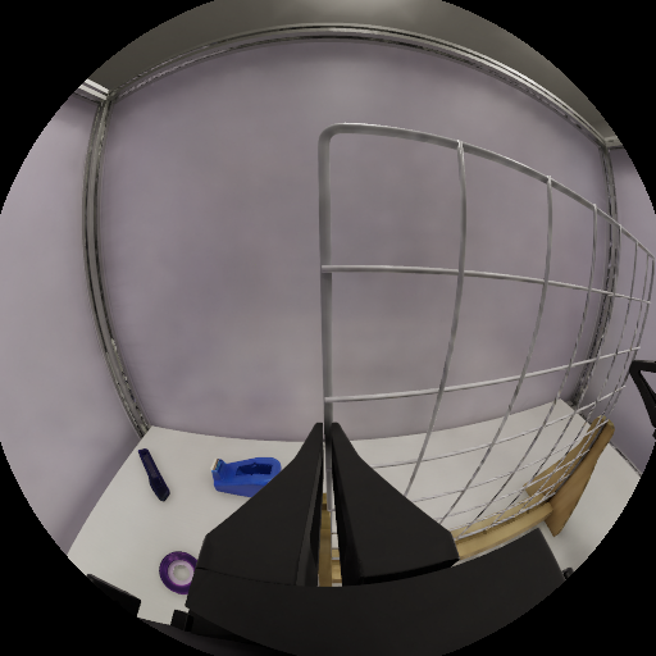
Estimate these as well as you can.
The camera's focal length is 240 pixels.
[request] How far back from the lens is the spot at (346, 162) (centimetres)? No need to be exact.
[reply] 27
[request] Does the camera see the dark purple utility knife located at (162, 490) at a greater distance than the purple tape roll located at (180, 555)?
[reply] Yes
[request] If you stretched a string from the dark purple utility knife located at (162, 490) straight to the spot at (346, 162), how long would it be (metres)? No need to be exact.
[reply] 0.59
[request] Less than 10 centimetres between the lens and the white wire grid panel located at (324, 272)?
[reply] Yes
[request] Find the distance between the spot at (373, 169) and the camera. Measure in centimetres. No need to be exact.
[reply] 28
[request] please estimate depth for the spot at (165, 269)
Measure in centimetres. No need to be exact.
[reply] 32
